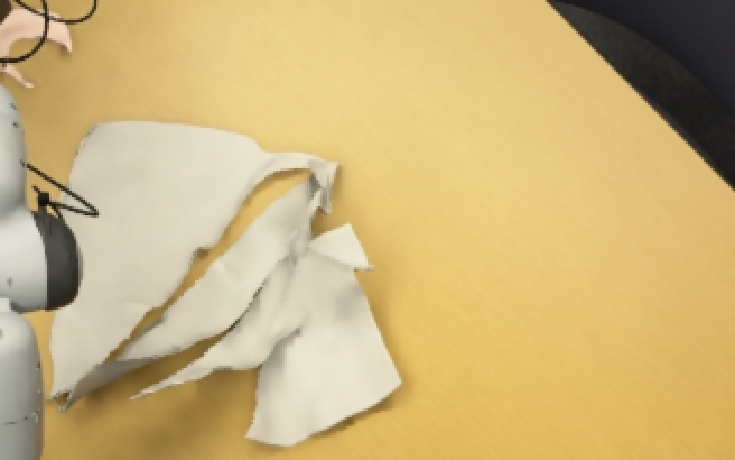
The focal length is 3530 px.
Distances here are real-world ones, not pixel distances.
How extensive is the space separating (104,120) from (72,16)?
0.504ft

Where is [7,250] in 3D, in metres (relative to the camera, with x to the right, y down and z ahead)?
(-0.410, 0.023, 4.021)

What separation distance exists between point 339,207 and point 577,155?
318 millimetres

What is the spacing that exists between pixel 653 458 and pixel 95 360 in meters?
0.72

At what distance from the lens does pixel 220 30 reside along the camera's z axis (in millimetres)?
4656

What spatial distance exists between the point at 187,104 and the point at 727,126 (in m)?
1.35

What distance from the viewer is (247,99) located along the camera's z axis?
15.162 ft

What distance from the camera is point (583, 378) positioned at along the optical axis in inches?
176.76

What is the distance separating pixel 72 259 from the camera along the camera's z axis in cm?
404.3

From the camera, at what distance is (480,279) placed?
4.54 m

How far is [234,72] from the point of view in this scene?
4635 millimetres

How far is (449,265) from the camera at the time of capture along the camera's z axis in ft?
14.90

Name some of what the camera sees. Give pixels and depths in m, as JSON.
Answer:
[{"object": "jagged off-white sheet", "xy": [310, 364], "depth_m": 4.476}]

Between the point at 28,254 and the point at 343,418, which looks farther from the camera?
the point at 343,418

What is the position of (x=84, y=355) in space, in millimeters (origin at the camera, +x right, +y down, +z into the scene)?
(-361, 160, 4489)

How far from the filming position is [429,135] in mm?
4605
